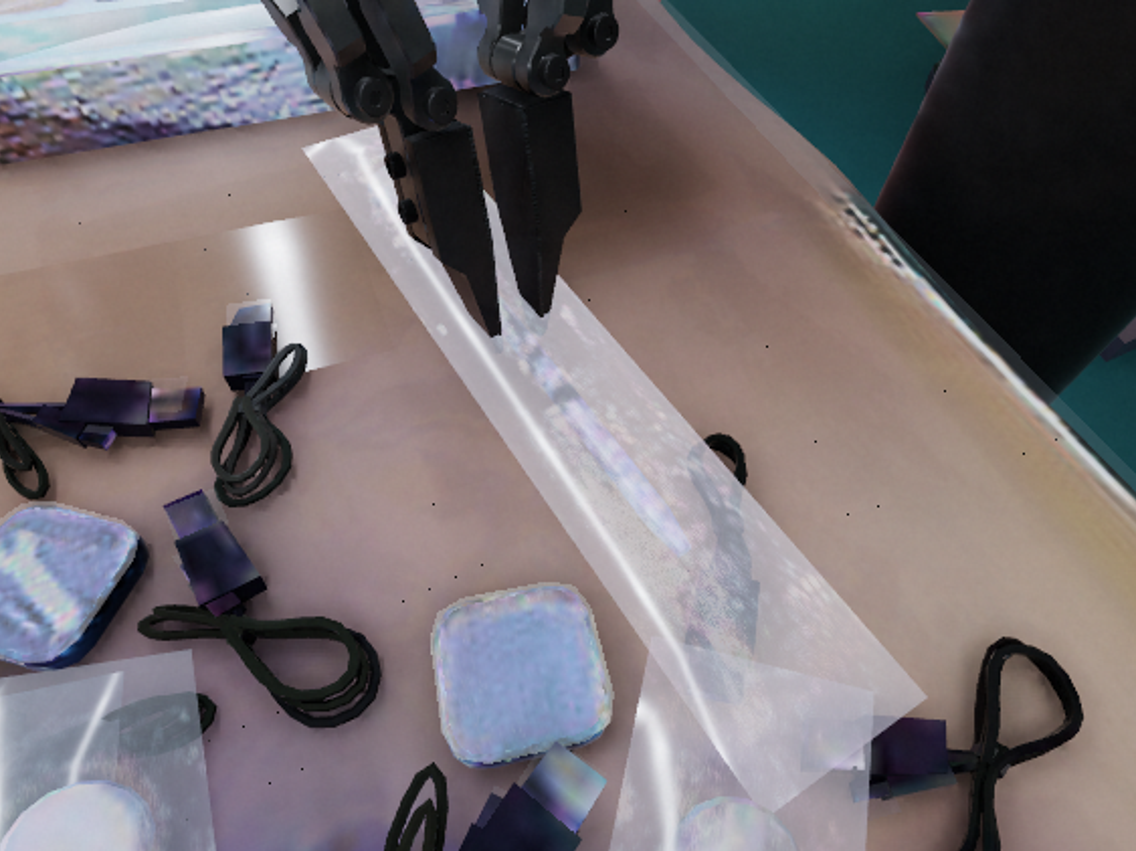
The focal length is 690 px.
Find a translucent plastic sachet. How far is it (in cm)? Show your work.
Pixel: (704, 811)
Edges: (618, 802), (864, 850)
Span in the image = √((864 - 618)² + (850 - 802)²) = 251 px
Real span ≈ 4.2 cm
Depth = focal length · real span / span in the image = 690 · 4.2 / 251 = 11.5 cm
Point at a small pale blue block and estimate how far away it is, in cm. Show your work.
Pixel: (502, 678)
Edges: (436, 692), (604, 653)
Span in the image = √((604 - 436)² + (692 - 653)²) = 172 px
Real span ≈ 4.0 cm
Depth = focal length · real span / span in the image = 690 · 4.0 / 172 = 16.0 cm
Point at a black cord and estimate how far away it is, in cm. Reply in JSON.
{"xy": [894, 775], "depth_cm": 15.3}
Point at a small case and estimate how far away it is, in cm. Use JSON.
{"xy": [61, 595], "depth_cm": 16.9}
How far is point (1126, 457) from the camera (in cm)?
119.9
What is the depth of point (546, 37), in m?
0.138
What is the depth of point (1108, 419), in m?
1.245
